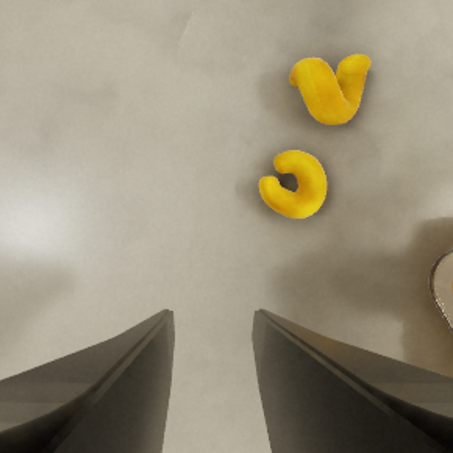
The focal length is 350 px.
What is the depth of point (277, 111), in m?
0.187
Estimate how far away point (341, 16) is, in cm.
19.4
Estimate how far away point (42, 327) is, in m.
0.173
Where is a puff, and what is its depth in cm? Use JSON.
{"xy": [347, 86], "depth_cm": 17.6}
